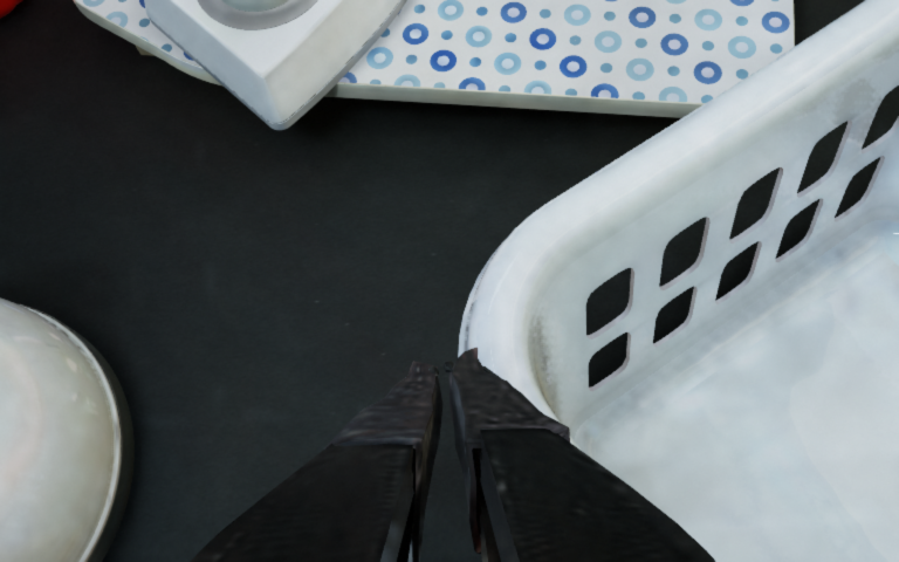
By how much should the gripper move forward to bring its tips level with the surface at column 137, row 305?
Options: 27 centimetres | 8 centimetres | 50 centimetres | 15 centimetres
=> 15 centimetres
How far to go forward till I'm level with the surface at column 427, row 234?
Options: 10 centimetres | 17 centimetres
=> 17 centimetres
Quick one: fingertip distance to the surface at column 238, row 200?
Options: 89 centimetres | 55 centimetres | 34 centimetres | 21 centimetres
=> 21 centimetres
